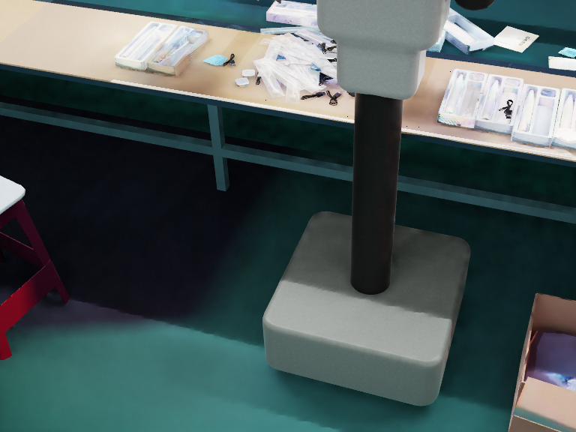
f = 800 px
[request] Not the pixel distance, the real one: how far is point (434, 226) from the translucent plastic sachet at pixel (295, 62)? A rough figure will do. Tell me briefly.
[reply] About 3 feet, straight-line.
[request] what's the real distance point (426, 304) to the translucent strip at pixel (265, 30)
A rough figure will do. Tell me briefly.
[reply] About 4 feet.
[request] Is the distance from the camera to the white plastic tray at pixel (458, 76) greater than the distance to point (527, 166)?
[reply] no
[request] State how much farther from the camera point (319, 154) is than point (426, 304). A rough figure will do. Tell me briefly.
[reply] Roughly 3 feet.
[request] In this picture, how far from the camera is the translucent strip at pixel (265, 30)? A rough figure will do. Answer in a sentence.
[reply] It's 9 feet away.
